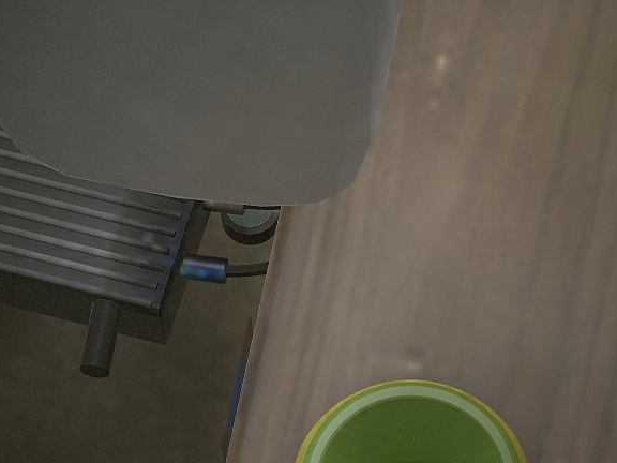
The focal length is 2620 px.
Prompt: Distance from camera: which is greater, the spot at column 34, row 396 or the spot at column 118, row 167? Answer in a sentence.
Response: Out of the spot at column 34, row 396 and the spot at column 118, row 167, the one further from the camera is the spot at column 34, row 396.

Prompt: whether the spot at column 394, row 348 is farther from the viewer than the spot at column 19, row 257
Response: no

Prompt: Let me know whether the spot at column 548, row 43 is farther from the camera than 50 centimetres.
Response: yes

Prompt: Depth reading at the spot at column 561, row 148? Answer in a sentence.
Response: The spot at column 561, row 148 sits 67.2 centimetres from the camera.

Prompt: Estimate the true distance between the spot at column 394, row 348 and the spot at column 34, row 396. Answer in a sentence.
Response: The estimated distance from the spot at column 34, row 396 to the spot at column 394, row 348 is 95.4 centimetres.

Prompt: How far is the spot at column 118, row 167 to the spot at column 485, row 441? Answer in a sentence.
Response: Measured in 3D, the distance from the spot at column 118, row 167 to the spot at column 485, row 441 is 34.2 centimetres.

